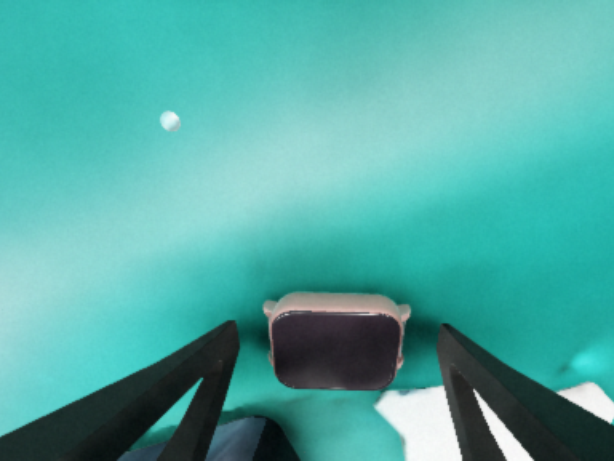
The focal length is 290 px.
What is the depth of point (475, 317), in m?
0.11
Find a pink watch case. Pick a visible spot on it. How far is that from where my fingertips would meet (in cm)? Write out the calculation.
Where the fingertips would meet: at (338, 334), depth ≈ 11.4 cm
Pink watch case: at (357, 343), depth ≈ 10.1 cm
Forward = object depth − fingertip depth = 10.1 − 11.4 = -1.3 cm
Right of the fingertips ≈ 0.7 cm
Down from the fingertips ≈ -0.2 cm
Distance = √(forward² + right² + down²) = √((-1.3)² + 0.7² + (-0.2)²) = 1.5 cm
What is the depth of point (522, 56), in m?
0.08
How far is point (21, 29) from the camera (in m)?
0.08
